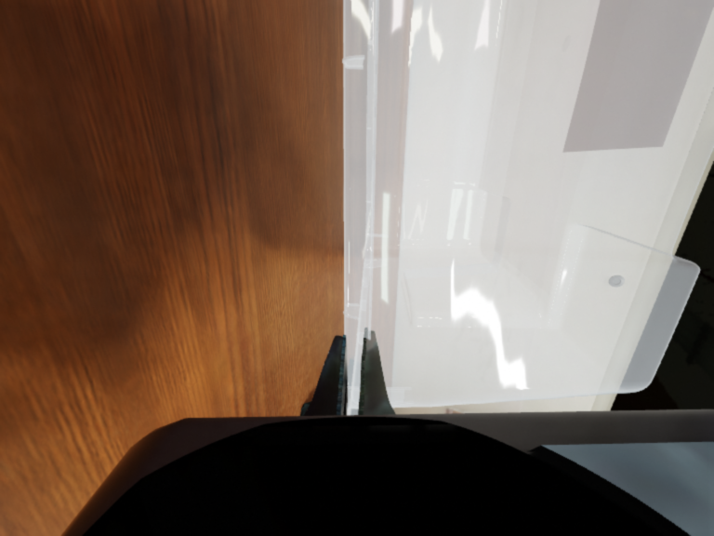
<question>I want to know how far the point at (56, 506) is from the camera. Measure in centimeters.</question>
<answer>11.6cm</answer>
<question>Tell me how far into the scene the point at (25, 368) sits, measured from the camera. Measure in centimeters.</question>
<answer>10.2cm</answer>
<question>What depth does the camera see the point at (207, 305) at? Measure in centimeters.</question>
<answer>16.9cm</answer>
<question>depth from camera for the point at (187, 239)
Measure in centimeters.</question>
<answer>15.1cm</answer>
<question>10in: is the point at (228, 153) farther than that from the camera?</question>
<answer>No</answer>
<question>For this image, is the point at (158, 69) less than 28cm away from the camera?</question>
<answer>Yes</answer>
